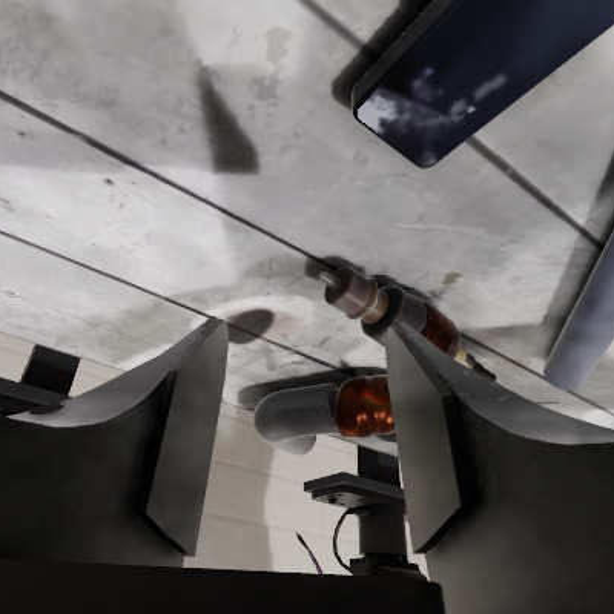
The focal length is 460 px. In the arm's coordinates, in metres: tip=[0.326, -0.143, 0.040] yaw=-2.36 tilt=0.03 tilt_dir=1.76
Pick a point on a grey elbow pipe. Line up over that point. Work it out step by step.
Grey elbow pipe: at (324, 404)
Where the gripper would land: (309, 155)
Error right in the picture ≈ 0.015 m
Error up in the picture ≈ -0.198 m
Picture right, in the arm's axes = (cos(yaw), sin(yaw)) = (cos(-2.36), sin(-2.36)) = (-0.710, -0.704)
Picture up, in the arm's axes = (-sin(yaw), cos(yaw)) = (0.704, -0.710)
Move = error right × picture right + error up × picture up = 0.015 × (-0.710, -0.704) + (-0.198) × (0.704, -0.710) = (-0.150, 0.130) m
Goal = tip + move = (0.326, -0.143) + (-0.150, 0.130) = (0.176, -0.013) m
Distance to move = √((-0.150)² + 0.130²) = 0.198 m
Lined up to begin with (within 0.02 m)? 0.198 ≥ 0.02, so no
